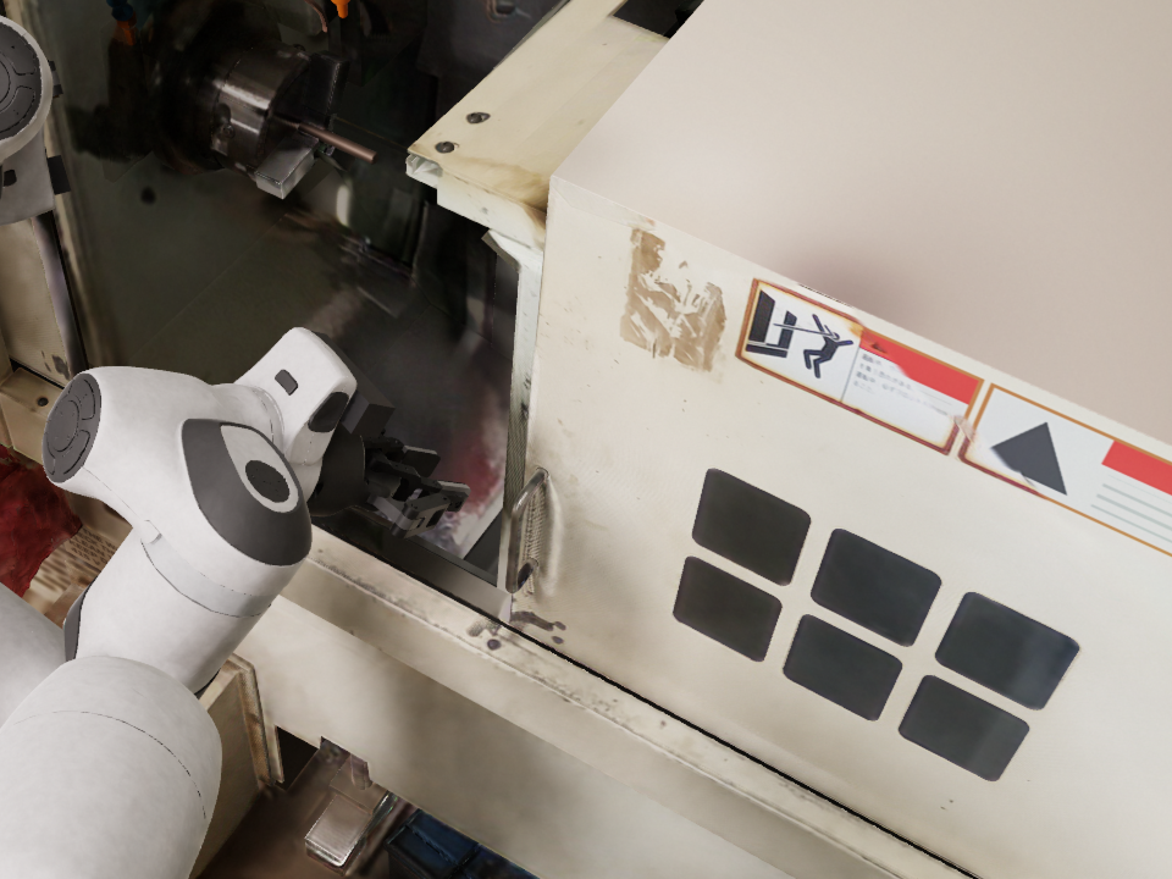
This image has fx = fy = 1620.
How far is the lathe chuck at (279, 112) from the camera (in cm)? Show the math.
Real span ~ 15.5 cm
Edges: (259, 188), (299, 44)
Span in pixels = sqrt((299 - 259)**2 + (188 - 44)**2) = 149 px
Distance = focal length * real span / span in pixels = 1620 * 15.5 / 149 = 168.5 cm
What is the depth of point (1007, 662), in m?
1.105
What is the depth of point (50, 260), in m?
1.465
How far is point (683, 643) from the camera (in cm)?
131.3
